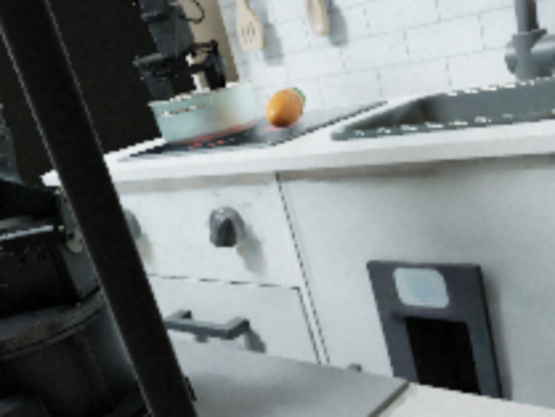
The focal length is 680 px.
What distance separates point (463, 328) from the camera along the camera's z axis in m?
0.548

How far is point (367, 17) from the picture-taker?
2.635 ft

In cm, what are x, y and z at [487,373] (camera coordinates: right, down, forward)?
(16.4, 12.8, 50.1)

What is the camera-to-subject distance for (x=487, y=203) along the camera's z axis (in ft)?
1.508

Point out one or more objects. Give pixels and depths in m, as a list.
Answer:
- pot [216,112]: 0.783 m
- wooden spoon [319,6]: 0.819 m
- wooden slotted spatula [256,35]: 0.910 m
- faucet [535,51]: 0.624 m

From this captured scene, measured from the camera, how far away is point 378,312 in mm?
564

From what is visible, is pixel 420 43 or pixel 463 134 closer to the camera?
pixel 463 134

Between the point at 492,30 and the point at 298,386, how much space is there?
0.452m

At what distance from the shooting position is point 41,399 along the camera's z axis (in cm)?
41.2

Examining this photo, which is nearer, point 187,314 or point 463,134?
point 463,134

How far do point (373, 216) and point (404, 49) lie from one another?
1.024 feet

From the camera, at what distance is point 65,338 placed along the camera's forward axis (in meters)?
0.415

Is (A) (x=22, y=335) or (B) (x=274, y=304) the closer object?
(A) (x=22, y=335)

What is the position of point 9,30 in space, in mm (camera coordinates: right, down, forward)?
(-69, -46, 200)

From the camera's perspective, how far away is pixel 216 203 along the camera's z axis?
68.3 centimetres

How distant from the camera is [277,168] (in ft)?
1.939

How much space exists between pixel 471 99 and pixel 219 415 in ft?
1.343

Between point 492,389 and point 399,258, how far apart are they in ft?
0.416
